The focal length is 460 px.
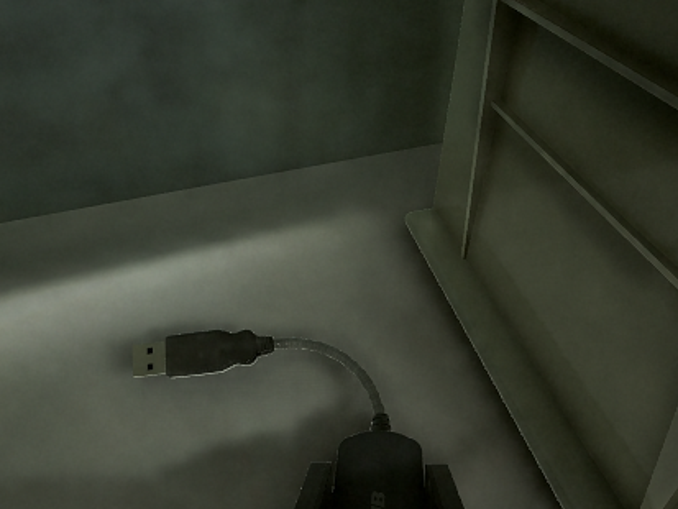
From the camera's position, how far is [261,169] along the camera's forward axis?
0.311 metres

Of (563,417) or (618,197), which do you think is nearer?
(618,197)

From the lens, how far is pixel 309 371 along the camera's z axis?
202 millimetres

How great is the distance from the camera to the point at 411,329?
21.7cm

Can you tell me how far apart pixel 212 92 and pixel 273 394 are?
17.2 centimetres

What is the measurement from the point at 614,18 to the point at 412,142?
0.725 ft

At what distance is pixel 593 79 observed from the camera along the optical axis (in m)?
0.126

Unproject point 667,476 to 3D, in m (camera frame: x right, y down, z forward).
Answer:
(0.091, 0.061, 0.116)

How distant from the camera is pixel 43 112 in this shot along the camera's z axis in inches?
9.83

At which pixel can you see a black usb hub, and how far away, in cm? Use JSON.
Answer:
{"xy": [363, 488], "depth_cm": 14.2}

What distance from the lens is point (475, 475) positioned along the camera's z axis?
167 mm

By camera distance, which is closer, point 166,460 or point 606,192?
point 606,192

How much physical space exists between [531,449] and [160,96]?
251 mm

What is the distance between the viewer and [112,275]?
0.248 m

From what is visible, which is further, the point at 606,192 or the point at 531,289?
the point at 531,289

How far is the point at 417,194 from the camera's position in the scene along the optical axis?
0.296 meters

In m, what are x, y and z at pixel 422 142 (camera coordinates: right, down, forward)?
(0.063, -0.083, 0.338)

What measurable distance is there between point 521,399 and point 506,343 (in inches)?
1.09
